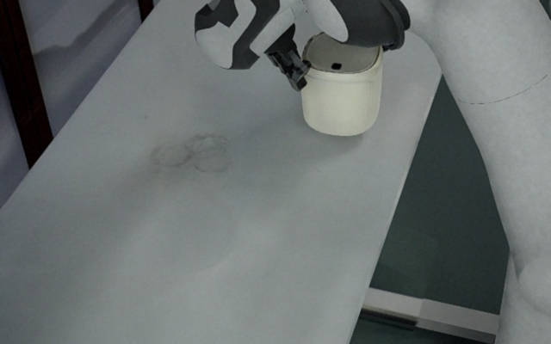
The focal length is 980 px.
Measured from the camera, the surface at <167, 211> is 1.54m away.
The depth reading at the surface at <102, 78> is 1.82m.
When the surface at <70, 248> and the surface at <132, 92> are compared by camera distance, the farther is the surface at <132, 92>.
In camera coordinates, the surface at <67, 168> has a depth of 1.63m.
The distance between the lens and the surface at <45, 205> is 1.56m.
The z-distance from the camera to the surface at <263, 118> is 1.71m.
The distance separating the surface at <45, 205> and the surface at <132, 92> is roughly 0.31m.
